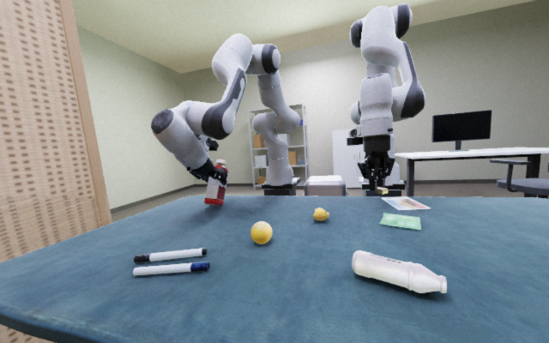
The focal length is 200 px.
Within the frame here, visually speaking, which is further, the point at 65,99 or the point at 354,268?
the point at 65,99

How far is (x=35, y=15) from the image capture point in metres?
0.559

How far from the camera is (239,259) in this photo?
1.306 feet

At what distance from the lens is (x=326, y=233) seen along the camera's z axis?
485mm

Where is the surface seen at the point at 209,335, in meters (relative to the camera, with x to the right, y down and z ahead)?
(-0.078, 0.197, 0.238)

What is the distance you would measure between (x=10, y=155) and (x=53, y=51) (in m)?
0.329

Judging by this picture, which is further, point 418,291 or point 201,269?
point 201,269

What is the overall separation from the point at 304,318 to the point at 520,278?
13.09 inches

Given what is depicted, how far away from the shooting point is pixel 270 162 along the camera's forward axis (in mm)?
1056

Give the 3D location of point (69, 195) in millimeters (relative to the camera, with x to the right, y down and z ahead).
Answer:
(-642, 76, 618)

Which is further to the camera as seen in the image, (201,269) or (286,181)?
(286,181)

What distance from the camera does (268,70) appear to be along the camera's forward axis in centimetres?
77.8

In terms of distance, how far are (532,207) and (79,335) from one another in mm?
1036

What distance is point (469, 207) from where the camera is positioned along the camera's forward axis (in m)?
0.595

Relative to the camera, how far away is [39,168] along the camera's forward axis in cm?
56.2

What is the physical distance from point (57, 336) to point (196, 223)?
0.358 metres

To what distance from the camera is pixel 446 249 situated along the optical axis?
1.250 feet
